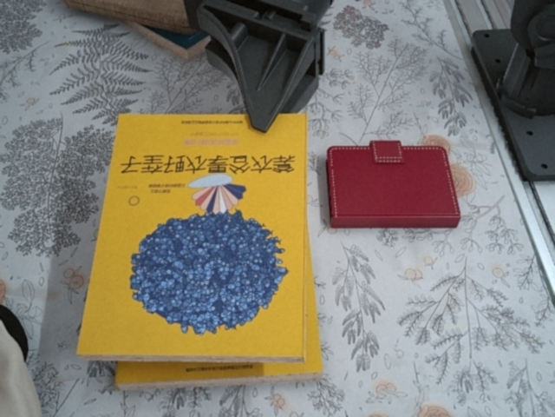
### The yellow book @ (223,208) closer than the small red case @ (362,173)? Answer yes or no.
yes

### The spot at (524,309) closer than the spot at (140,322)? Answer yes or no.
no

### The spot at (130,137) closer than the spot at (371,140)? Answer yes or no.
yes

